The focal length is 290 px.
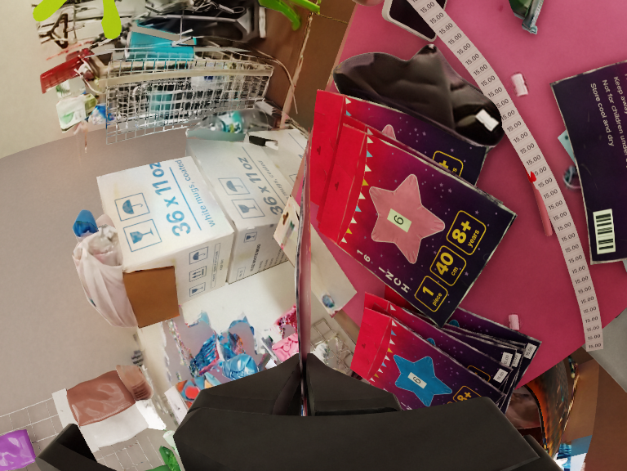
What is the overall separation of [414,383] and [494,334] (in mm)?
154

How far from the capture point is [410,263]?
1.100ft

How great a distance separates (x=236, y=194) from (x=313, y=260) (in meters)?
0.430

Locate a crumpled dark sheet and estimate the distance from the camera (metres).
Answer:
(420, 94), 0.255 metres

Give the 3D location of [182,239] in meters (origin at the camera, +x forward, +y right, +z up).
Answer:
(0.651, -0.320, -0.011)

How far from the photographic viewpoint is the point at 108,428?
45.1cm

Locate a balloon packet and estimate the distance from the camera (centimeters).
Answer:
(303,300), 8.6 centimeters

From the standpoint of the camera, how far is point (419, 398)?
0.378m

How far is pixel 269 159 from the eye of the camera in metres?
1.077

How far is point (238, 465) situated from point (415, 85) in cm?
31.5

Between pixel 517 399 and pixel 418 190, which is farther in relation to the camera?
pixel 517 399

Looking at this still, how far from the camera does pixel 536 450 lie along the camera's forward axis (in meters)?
0.031

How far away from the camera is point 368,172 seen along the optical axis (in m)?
0.343

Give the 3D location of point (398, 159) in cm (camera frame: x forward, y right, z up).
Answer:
(30.5, 9.6, 8.6)

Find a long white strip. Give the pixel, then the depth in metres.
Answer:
(484,82), 0.208 metres

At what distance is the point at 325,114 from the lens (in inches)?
14.39

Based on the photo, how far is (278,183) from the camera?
0.998 m

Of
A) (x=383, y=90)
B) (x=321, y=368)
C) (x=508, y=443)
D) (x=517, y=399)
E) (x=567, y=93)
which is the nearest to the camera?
(x=508, y=443)

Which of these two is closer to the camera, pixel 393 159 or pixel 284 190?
pixel 393 159

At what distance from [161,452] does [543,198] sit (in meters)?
0.824

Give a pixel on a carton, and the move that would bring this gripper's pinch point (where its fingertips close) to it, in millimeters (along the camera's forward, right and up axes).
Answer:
(166, 208), offset (552, -379, 133)
